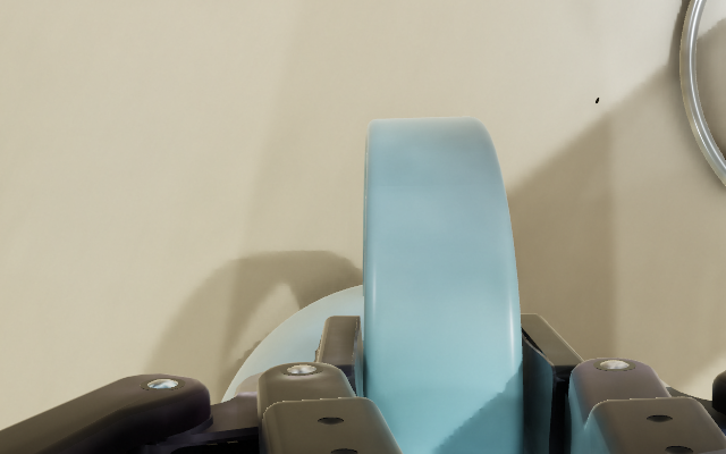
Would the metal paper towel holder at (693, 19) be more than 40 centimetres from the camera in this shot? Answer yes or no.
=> no
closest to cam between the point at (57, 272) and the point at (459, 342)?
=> the point at (459, 342)
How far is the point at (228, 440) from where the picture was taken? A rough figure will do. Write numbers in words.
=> eleven centimetres
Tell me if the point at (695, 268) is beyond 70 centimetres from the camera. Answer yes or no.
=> no
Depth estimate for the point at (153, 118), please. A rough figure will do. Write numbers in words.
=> twenty-nine centimetres
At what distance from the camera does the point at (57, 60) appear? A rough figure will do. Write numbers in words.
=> twenty-nine centimetres
